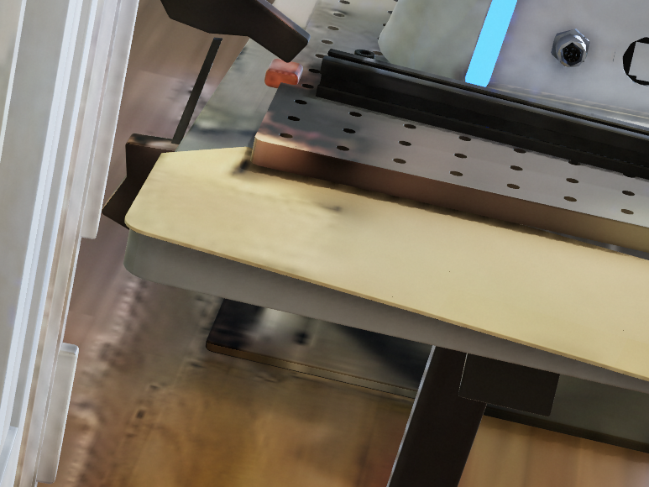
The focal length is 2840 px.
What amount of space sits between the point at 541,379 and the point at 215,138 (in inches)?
7.46

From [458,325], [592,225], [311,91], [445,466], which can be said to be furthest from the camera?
[445,466]

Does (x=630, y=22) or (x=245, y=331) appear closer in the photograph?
(x=630, y=22)

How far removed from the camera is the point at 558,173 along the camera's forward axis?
4.152ft

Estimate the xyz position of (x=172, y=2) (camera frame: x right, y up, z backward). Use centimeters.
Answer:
(-7.0, 11.0, -130.1)

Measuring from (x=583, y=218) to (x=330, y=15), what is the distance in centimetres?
25.4

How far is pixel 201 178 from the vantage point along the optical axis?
121.2 cm

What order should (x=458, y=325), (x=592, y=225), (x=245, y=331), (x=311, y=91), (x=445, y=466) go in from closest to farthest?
1. (x=458, y=325)
2. (x=592, y=225)
3. (x=311, y=91)
4. (x=445, y=466)
5. (x=245, y=331)

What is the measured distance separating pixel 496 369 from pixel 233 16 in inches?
8.62

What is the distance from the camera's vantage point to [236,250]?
1.145 m

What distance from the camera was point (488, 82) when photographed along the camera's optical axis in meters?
1.331

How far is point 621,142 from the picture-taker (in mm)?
1278

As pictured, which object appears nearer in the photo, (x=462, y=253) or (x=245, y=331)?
(x=462, y=253)

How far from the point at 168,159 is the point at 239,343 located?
6.612ft

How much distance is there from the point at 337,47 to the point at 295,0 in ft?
0.412

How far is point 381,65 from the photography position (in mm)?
1303

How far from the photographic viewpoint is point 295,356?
3.232 m

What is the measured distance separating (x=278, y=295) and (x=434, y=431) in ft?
1.556

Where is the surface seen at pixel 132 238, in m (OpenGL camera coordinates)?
(-0.078, 0.002, -1.161)

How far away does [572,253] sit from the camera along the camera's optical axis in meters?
1.213

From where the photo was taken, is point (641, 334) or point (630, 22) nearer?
point (641, 334)

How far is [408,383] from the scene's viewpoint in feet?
10.577

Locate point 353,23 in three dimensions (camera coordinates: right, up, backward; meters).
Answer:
(0.014, 0.110, -1.422)
